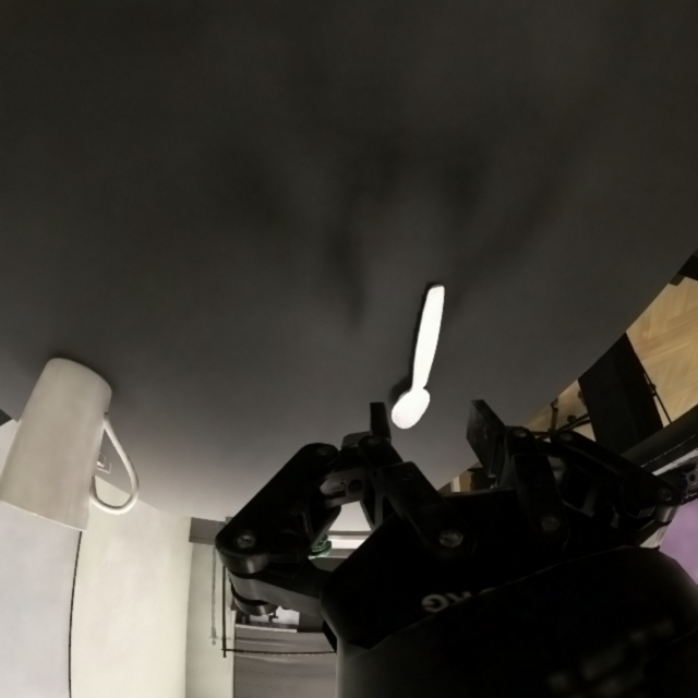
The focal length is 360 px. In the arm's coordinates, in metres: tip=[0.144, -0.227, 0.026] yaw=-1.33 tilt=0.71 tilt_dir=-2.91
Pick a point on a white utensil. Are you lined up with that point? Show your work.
White utensil: pixel (414, 408)
Where the gripper would land if it went straight down: (417, 343)
Error right in the image: about 0.010 m
Error up in the image: about -0.092 m
Image right, in the arm's axes = (cos(yaw), sin(yaw)) = (cos(-1.33), sin(-1.33)) = (0.238, -0.971)
Image up, in the arm's axes = (-sin(yaw), cos(yaw)) = (0.971, 0.238)
Move = error right * image right + error up * image up = 0.010 * (0.238, -0.971) + (-0.092) * (0.971, 0.238) = (-0.087, -0.032) m
Goal = tip + move = (0.144, -0.227) + (-0.087, -0.032) = (0.057, -0.259) m
Length of the move = sqrt((-0.087)^2 + (-0.032)^2) = 0.093 m
Lined up (within 0.02 m)? 0.093 >= 0.02, so no
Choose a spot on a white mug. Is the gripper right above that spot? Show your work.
White mug: pixel (72, 413)
Where the gripper would land if it went straight down: (417, 343)
Error right in the image: about -0.250 m
Error up in the image: about -0.034 m
Image right, in the arm's axes = (cos(yaw), sin(yaw)) = (cos(-1.33), sin(-1.33)) = (0.238, -0.971)
Image up, in the arm's axes = (-sin(yaw), cos(yaw)) = (0.971, 0.238)
Move = error right * image right + error up * image up = -0.250 * (0.238, -0.971) + (-0.034) * (0.971, 0.238) = (-0.093, 0.235) m
Goal = tip + move = (0.144, -0.227) + (-0.093, 0.235) = (0.051, 0.008) m
Length of the move = sqrt((-0.093)^2 + 0.235^2) = 0.253 m
Lined up (within 0.02 m)? 0.253 >= 0.02, so no
